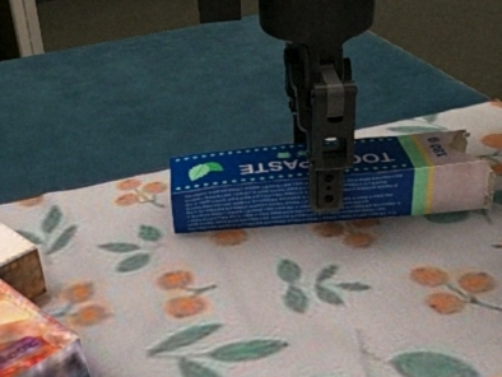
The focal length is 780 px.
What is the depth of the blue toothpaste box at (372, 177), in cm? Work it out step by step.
Real span ≈ 21.9 cm
Edge pixels: (171, 193), (490, 168)
Span in pixels = √((490 − 171)² + (193 − 168)²) = 320 px
Depth = focal length × real span / span in pixels = 780 × 21.9 / 320 = 53.4 cm
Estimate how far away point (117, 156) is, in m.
0.679
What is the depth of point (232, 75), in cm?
82.2
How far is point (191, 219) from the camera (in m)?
0.549
